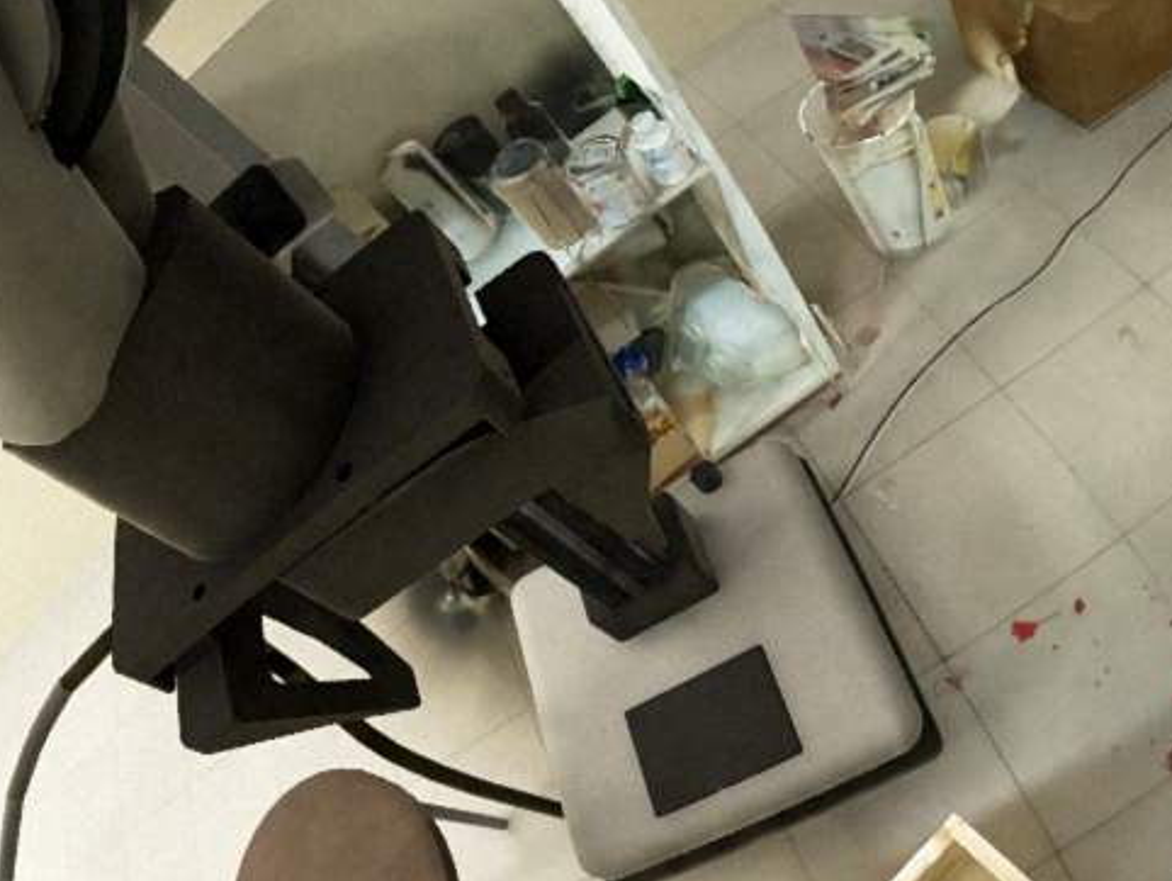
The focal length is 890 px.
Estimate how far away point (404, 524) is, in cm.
15.9
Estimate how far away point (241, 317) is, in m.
0.135
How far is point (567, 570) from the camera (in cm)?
99.2
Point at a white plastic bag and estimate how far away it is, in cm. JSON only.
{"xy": [762, 344], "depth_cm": 128.7}
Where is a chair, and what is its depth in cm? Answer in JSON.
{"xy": [385, 872], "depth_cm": 86.1}
